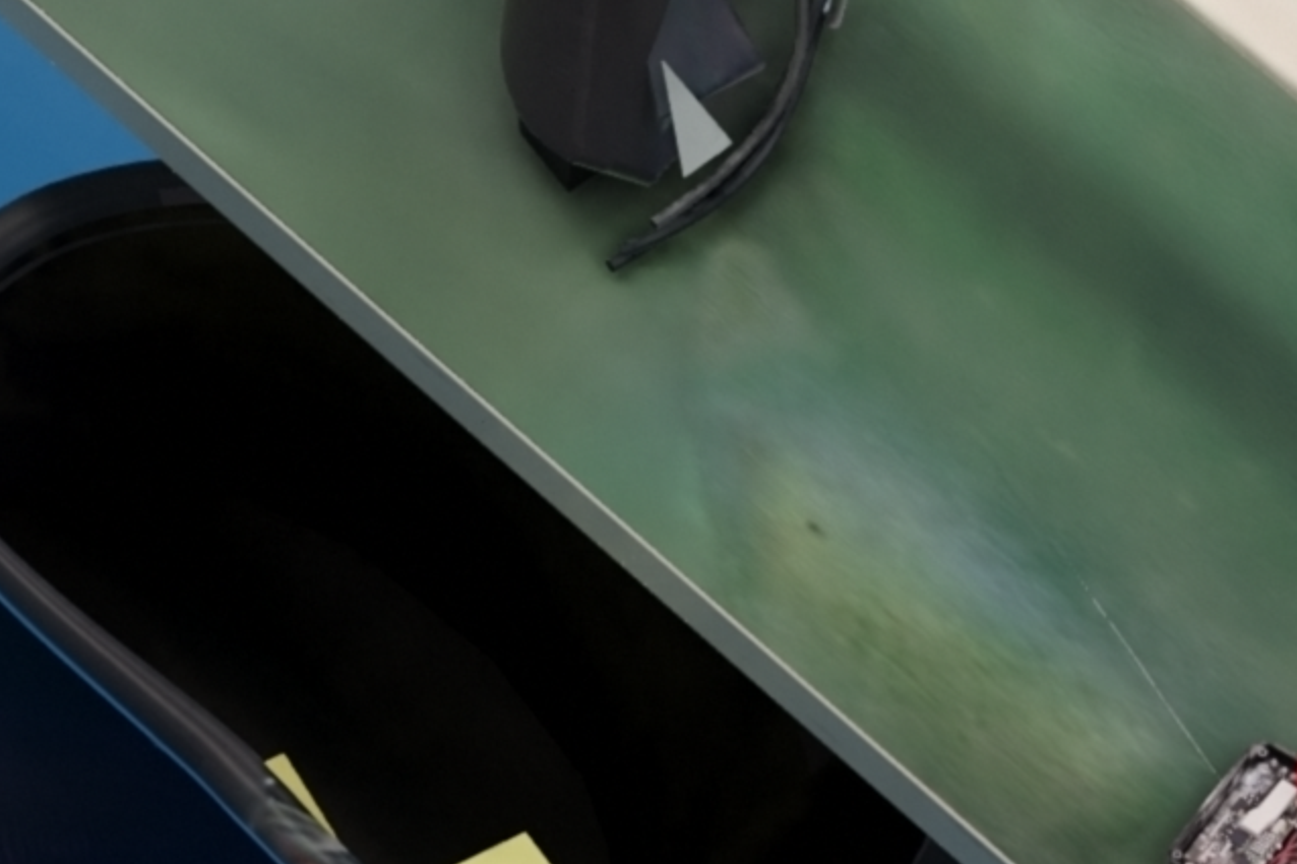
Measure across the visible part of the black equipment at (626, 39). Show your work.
Actual size: about 12.1 cm
Opposite edges: (498, 39), (752, 39)
Size in pixels = 752 - 498 = 254 px
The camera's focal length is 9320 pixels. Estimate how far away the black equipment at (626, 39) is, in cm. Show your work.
Distance from the camera = focal length * actual size / size in pixels = 9320 * 12.1 / 254 = 444.0 cm
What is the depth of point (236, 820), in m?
4.453
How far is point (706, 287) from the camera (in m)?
4.393
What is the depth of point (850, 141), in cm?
443.6
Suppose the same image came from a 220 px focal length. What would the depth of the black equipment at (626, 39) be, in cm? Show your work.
Distance from the camera = focal length * actual size / size in pixels = 220 * 12.1 / 254 = 10.5 cm
